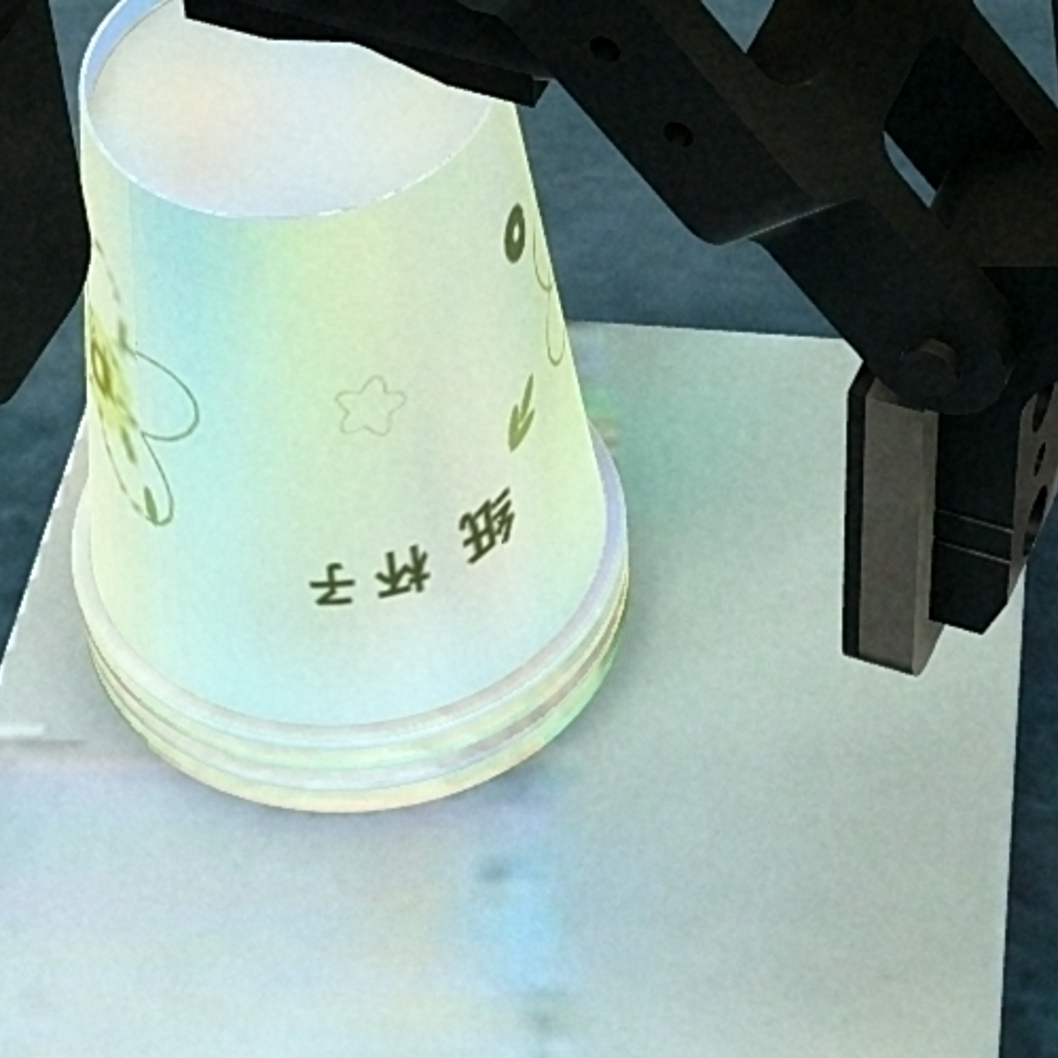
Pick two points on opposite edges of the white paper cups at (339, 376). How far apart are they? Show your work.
Actual span: about 6.6 cm
Edges: (86, 373), (577, 380)
Span in the image = sqrt((577 - 86)^2 + (380 - 373)^2) = 491 px
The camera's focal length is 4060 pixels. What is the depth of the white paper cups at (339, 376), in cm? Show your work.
Distance from the camera = focal length * actual span / span in the image = 4060 * 6.6 / 491 = 54.6 cm
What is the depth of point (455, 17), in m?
0.318
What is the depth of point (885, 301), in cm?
32.0
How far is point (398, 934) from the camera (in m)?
0.550
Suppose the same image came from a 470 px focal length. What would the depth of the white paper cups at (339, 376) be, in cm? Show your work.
Distance from the camera = focal length * actual span / span in the image = 470 * 6.6 / 491 = 6.3 cm
